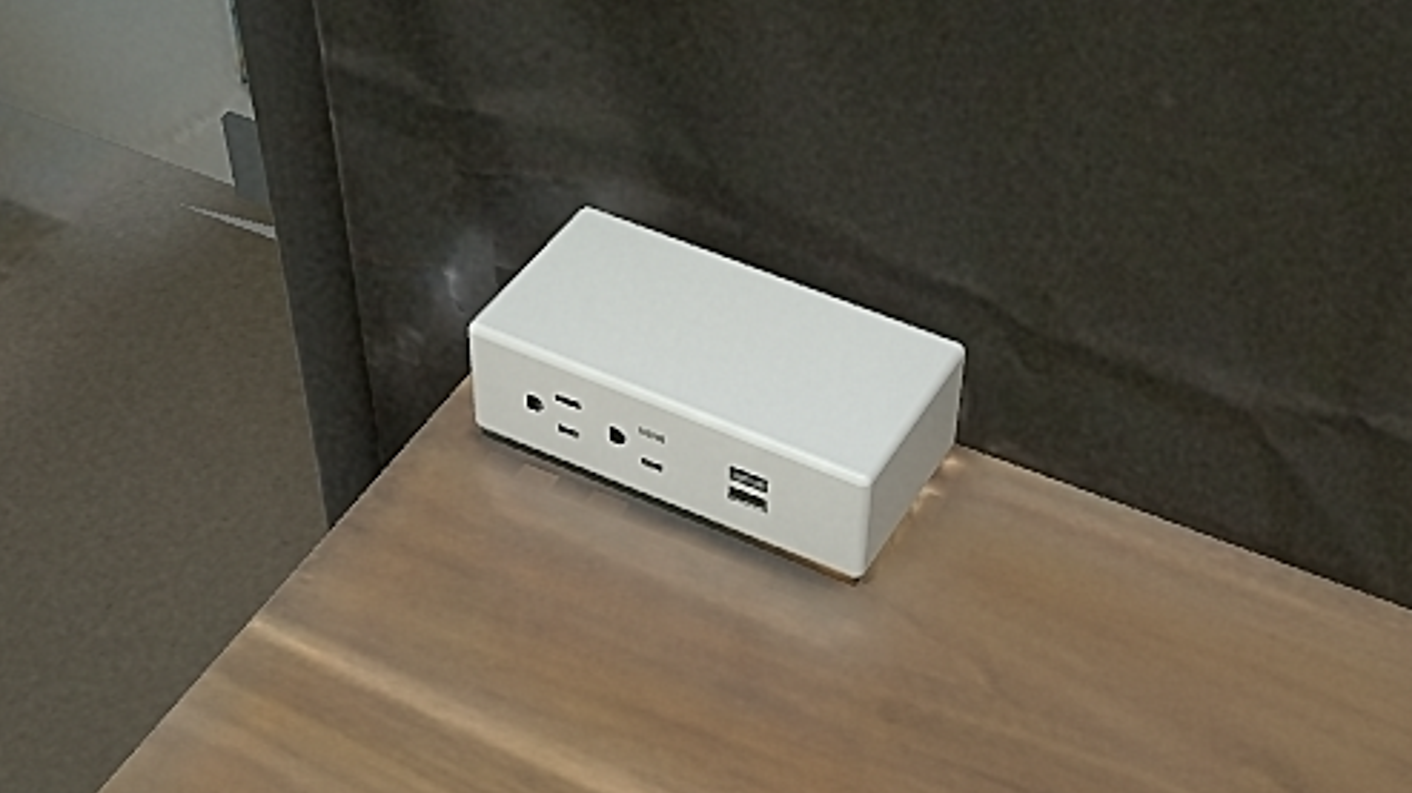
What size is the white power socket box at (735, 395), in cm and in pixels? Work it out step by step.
Physical size ~ 14.8 cm
Opposite edges: (495, 298), (931, 475)
Size in the image = sqrt((931 - 495)**2 + (475 - 298)**2) = 471 px
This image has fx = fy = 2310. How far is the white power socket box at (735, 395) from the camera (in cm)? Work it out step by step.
Depth = focal length * physical size / size in the image = 2310 * 14.8 / 471 = 72.6 cm
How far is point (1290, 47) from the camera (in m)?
0.602
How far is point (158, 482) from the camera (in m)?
1.901
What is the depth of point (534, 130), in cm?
76.0
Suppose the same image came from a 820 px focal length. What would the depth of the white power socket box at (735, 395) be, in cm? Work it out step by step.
Depth = focal length * physical size / size in the image = 820 * 14.8 / 471 = 25.8 cm
